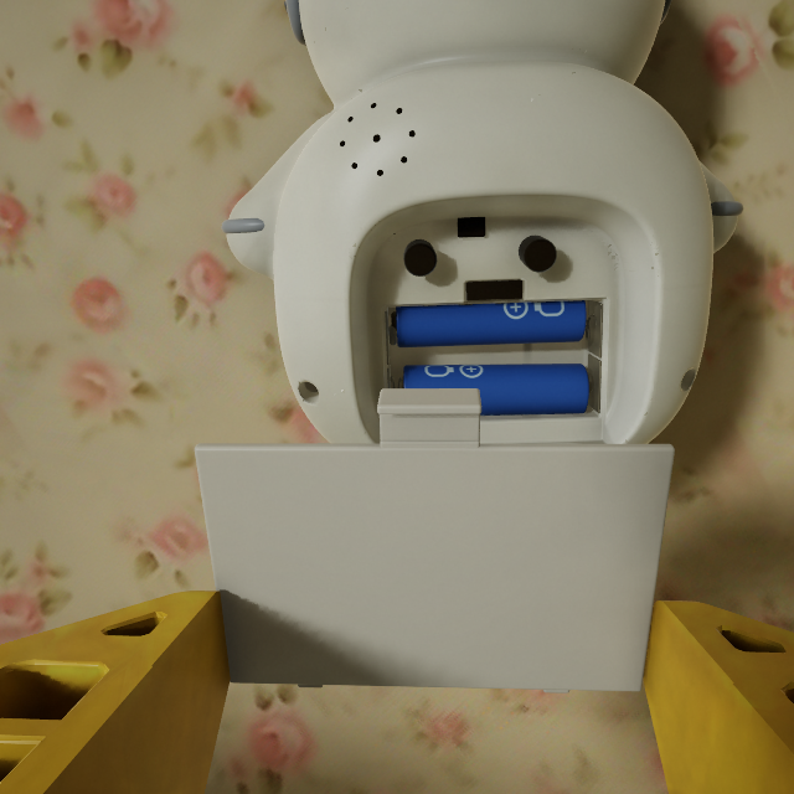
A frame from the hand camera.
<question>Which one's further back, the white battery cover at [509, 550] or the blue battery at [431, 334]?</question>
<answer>That's the blue battery.</answer>
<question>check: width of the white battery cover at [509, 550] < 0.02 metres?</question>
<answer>No.</answer>
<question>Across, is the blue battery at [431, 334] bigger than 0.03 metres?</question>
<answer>No.</answer>
